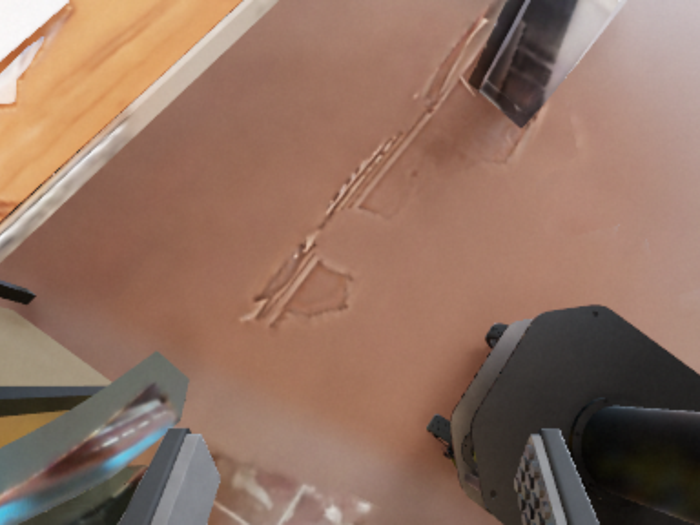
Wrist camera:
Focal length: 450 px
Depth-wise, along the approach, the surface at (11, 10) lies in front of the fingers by 235 mm.
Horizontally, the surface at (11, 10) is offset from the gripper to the left.
